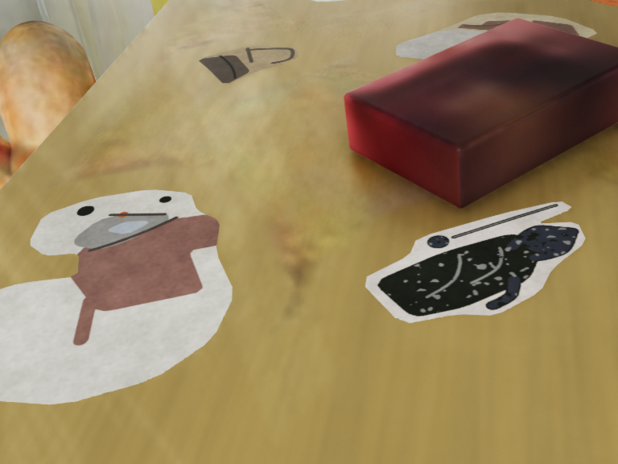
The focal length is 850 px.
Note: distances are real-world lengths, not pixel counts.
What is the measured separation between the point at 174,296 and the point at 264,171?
8.0cm

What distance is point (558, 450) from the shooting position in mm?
209

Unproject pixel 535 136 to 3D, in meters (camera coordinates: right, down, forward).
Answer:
(0.082, -0.035, 0.306)

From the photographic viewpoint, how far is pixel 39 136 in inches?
44.67

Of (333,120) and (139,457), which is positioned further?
(333,120)

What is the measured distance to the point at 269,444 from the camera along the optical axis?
8.77 inches

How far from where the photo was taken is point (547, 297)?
256 millimetres

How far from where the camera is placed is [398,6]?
1.554 feet

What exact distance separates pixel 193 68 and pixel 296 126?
3.75 inches

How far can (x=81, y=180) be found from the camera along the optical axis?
0.354 m

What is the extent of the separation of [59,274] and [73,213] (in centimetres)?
4.0

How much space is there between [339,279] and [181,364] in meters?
0.059

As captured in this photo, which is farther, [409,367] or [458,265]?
[458,265]

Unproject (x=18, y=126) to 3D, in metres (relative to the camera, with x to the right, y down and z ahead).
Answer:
(-0.391, -0.143, 1.140)

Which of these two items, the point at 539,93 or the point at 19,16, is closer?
the point at 539,93

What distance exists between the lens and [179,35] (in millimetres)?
480

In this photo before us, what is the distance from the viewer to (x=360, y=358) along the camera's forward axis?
0.245 meters

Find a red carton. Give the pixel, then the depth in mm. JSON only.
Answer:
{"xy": [496, 134], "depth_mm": 293}
